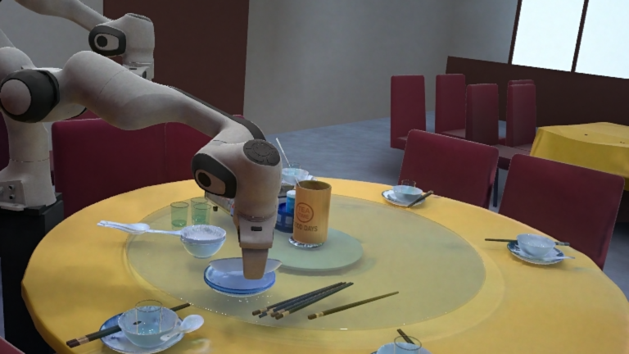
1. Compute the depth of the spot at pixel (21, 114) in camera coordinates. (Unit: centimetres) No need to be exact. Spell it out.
one hundred nineteen centimetres
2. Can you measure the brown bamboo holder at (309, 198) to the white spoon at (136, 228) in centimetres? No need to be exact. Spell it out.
forty-eight centimetres
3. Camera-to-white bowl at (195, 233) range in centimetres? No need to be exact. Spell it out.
one hundred sixty-two centimetres
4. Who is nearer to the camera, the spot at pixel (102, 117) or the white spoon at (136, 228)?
the spot at pixel (102, 117)
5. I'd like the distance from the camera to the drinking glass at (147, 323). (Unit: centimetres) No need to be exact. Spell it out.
one hundred nineteen centimetres
